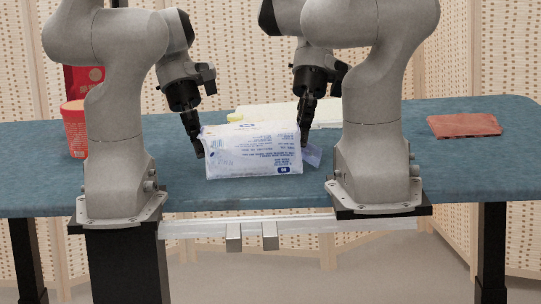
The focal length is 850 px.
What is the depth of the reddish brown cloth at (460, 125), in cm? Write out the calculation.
True size ≈ 16.0 cm
Edges: (430, 127), (499, 123)
Size in the image = sqrt((499 - 430)^2 + (127 - 123)^2) = 69 px
Distance from the camera = focal length * true size / size in the image = 850 * 16.0 / 69 = 197.1 cm
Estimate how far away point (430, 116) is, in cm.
212.7
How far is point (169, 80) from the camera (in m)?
1.891
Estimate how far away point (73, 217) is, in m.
1.646
